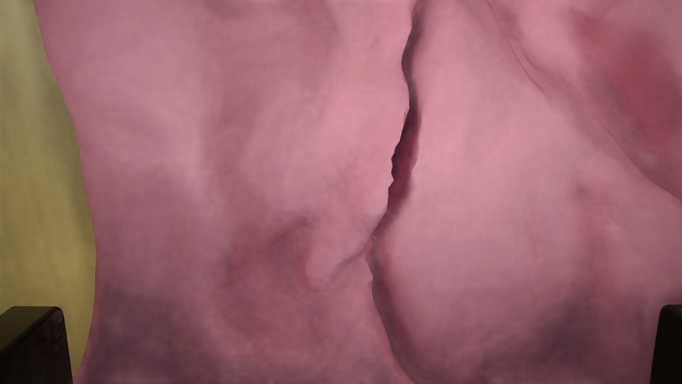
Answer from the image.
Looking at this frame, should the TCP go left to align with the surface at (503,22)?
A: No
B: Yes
A: No

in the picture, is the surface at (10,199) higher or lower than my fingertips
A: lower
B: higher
B: higher

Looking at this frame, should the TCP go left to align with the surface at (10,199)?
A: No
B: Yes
B: Yes

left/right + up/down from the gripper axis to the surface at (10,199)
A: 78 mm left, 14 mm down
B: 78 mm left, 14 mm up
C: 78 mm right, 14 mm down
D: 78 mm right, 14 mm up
B: 78 mm left, 14 mm up

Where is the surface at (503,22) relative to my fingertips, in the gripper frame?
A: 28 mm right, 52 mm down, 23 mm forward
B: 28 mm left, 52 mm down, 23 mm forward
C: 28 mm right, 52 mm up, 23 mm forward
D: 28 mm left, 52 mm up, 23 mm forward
C: 28 mm right, 52 mm up, 23 mm forward

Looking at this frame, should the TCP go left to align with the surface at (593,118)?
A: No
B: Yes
A: No

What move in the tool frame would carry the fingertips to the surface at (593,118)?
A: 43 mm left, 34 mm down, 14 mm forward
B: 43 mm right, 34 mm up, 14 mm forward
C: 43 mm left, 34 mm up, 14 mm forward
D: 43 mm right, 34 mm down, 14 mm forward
B: 43 mm right, 34 mm up, 14 mm forward

